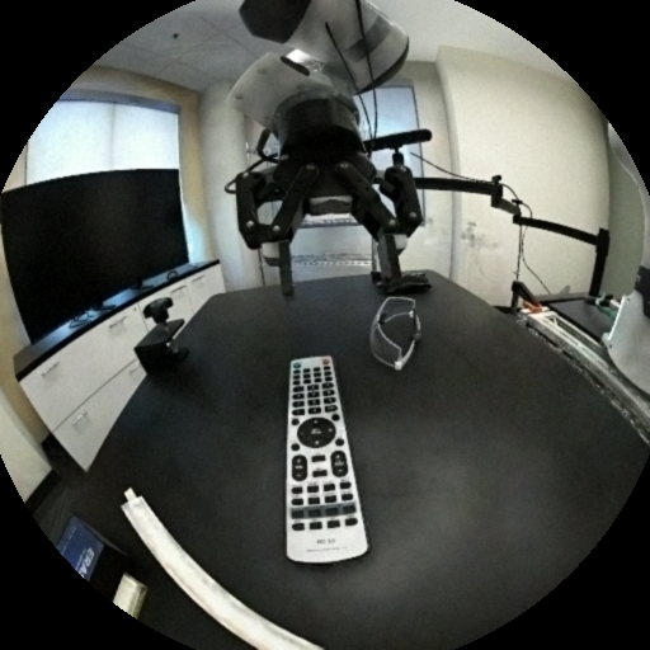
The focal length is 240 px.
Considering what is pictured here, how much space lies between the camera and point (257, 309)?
46.1cm

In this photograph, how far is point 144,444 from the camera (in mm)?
176

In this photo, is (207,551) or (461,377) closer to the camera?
(207,551)

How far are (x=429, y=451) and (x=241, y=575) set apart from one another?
16.6 centimetres

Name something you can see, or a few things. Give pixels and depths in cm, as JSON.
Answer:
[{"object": "clear safety glasses", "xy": [396, 304], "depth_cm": 36.3}, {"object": "black table clamp", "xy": [155, 310], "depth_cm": 27.0}, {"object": "remote control", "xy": [312, 522], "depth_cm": 10.7}, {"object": "long white stick", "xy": [145, 527], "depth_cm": 9.7}]

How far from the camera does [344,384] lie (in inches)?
9.84

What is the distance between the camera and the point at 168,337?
0.937ft

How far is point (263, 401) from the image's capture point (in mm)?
235

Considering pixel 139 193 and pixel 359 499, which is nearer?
pixel 359 499

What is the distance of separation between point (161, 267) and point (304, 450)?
1955mm

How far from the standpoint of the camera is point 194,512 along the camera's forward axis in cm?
12.4

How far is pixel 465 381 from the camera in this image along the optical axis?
0.742ft

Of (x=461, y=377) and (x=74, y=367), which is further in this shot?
(x=74, y=367)

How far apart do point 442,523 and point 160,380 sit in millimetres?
352

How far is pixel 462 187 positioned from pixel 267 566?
0.628 m

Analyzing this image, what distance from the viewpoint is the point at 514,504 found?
0.326 feet

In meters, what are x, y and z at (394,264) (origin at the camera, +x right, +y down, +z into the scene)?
(0.045, -0.039, 0.149)

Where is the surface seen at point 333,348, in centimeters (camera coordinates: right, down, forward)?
(1.1, 3.1, 31.3)
